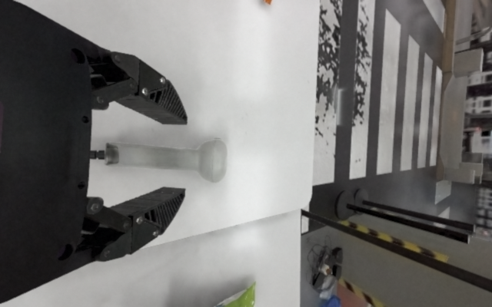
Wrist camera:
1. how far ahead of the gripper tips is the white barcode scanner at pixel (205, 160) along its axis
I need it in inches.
Approx. 1.5 inches.
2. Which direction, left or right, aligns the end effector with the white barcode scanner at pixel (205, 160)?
Right.
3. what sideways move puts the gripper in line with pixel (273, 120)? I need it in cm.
11.1 centimeters right.
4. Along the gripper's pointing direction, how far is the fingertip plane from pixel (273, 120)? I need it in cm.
Approx. 20.8 centimeters.
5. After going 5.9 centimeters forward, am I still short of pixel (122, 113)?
No.
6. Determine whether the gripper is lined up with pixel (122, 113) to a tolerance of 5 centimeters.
No.
